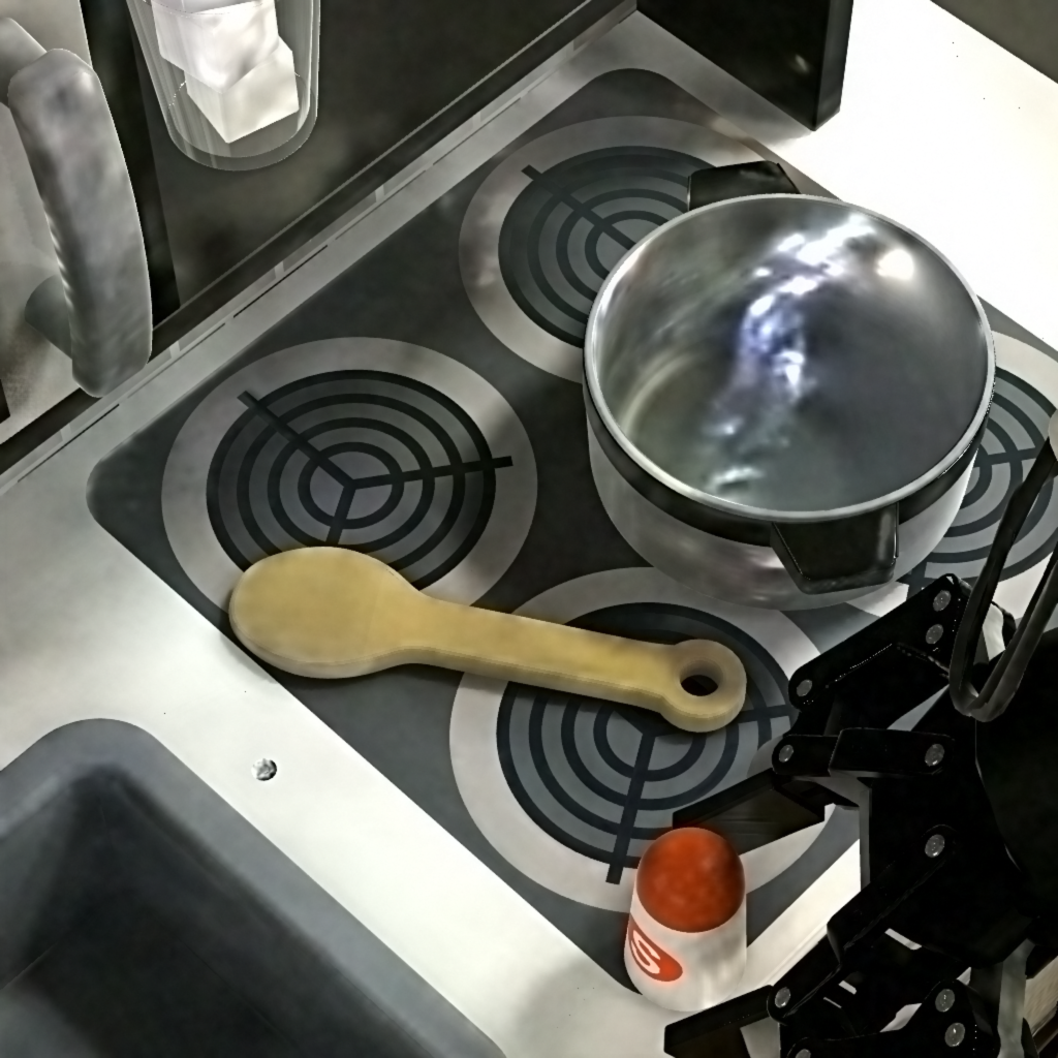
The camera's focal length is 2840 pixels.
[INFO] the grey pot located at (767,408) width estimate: 4.9 in
